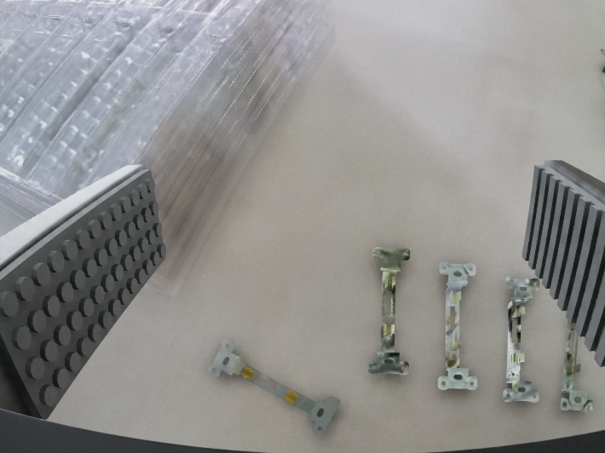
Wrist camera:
1. Gripper needs to face the grey metal bracket seen at (323, 421). What's the shift across and up/down? Answer in millimeters. Return JSON. Count right and up as positive.
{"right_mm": -16, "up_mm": -214}
2. Robot, is the spot at (492, 438) under 200 mm from your finger tips? Return JSON.
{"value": false}
3. How much should the claw move across and up or down to aim at the spot at (289, 196)? Answer in millimeters. Return JSON. Positive means right and up.
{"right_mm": -54, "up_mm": -98}
4. With 52 mm more along my pointing direction, would I still be short of the grey metal bracket seen at (323, 421)? Return JSON.
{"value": true}
5. Does the TCP fall short of the spot at (417, 160) after 500 mm along its heading? Return JSON.
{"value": false}
6. Tell me how much farther the gripper must advance to line up with the spot at (289, 196). Answer in millimeters. Return JSON.
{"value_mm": 286}
7. left/right distance from the fingertips to the spot at (417, 160)
Answer in millimeters. Return JSON. Positive means right.
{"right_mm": 68}
